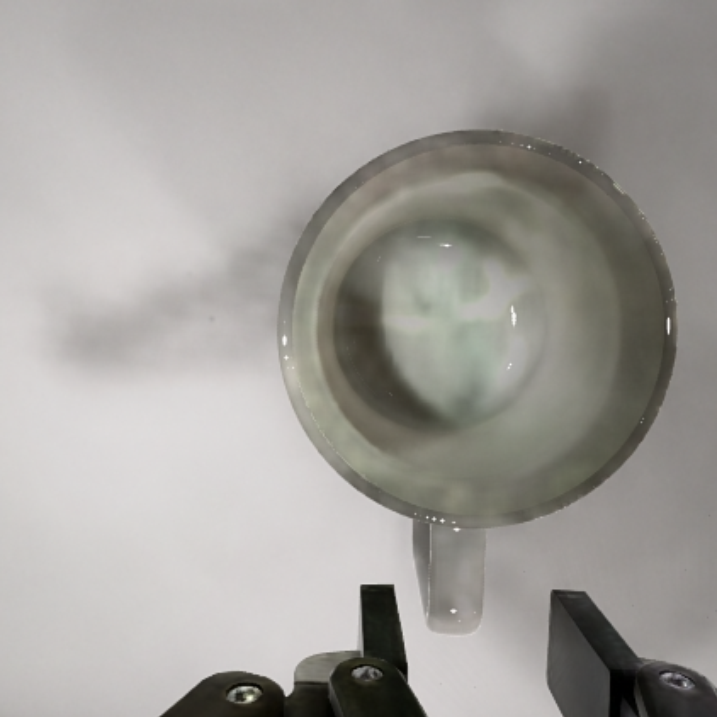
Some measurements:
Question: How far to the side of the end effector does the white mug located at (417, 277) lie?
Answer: For the white mug located at (417, 277): 0.002 meters left.

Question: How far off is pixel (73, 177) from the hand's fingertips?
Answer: The fingertips are 0.197 meters from pixel (73, 177).

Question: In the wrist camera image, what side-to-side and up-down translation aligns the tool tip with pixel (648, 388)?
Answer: Shift it 0.045 meters right and 0.050 meters up.

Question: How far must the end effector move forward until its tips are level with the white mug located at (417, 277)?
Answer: 0.100 meters or so.

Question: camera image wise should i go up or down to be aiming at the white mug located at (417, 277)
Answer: That's a move up.

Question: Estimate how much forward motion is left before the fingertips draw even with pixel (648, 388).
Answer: Pixel (648, 388) is 0.020 meters ahead.

